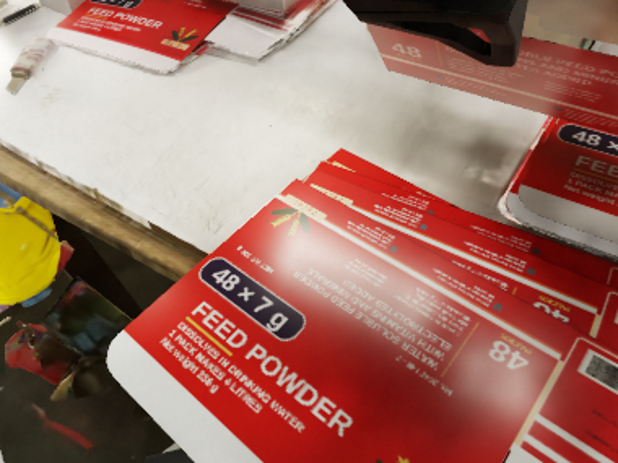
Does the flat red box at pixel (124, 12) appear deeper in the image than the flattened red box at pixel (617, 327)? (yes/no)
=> yes
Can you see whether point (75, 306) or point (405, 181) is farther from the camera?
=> point (75, 306)
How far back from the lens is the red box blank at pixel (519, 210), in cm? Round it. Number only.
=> 35
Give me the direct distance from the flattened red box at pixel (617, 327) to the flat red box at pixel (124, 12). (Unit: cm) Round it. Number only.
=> 62
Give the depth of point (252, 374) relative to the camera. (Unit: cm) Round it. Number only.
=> 27
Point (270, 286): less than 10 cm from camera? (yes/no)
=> no
